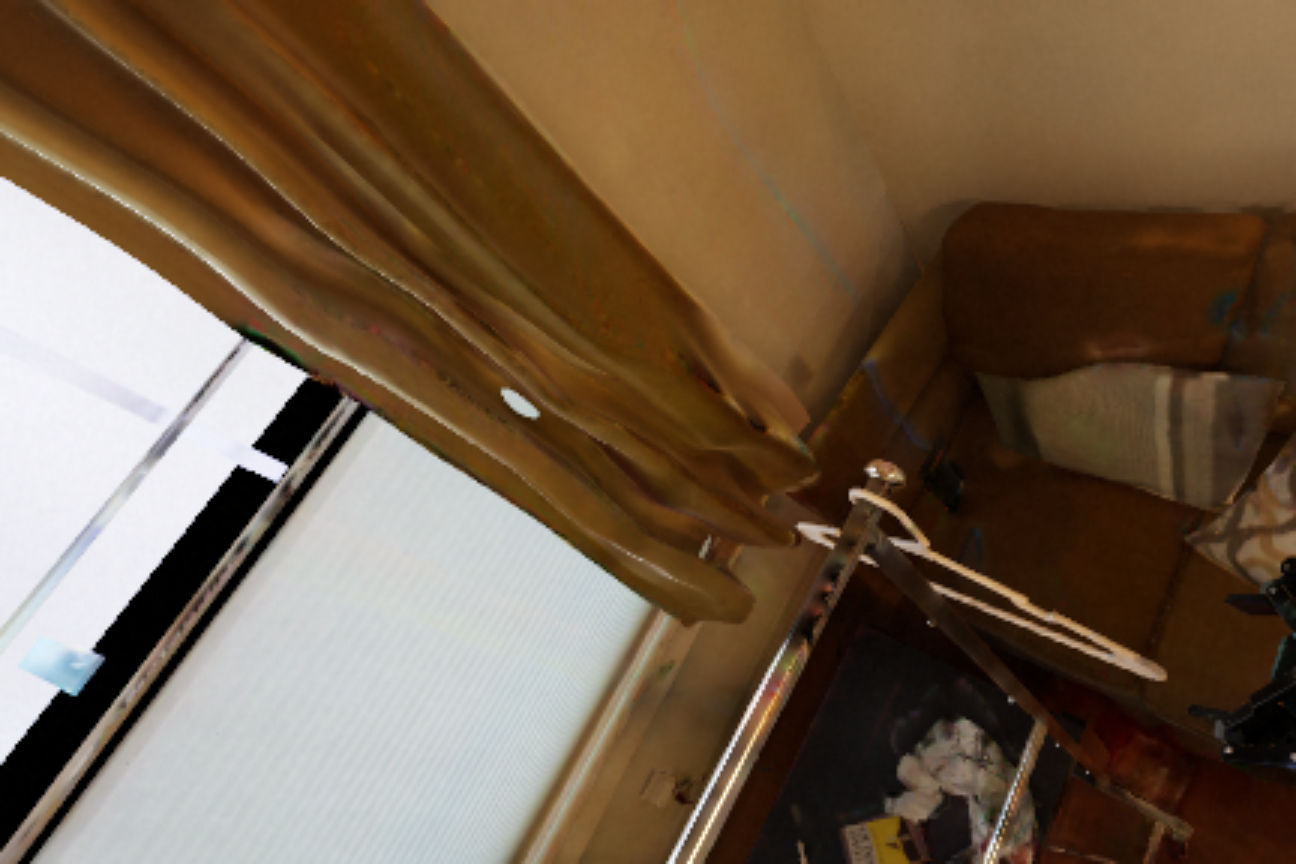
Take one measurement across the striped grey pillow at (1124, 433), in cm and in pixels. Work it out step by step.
Actual size ≈ 28.4 cm
Edges: (1119, 482), (1132, 363)
Size in pixels = √((1132 - 1119)² + (482 - 363)²) = 120 px
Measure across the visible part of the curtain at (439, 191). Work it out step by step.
Actual size ≈ 52.3 cm
Edges: (316, 380), (509, 85)
Size in pixels = √((509 - 316)² + (380 - 85)²) = 353 px
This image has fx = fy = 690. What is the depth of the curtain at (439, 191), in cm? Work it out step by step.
Depth = focal length × actual size / size in pixels = 690 × 52.3 / 353 = 102.2 cm
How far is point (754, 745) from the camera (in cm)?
50.5
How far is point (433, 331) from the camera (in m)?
1.114
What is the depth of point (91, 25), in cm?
66.0
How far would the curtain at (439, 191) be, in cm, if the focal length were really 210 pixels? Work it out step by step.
Depth = focal length × actual size / size in pixels = 210 × 52.3 / 353 = 31.1 cm
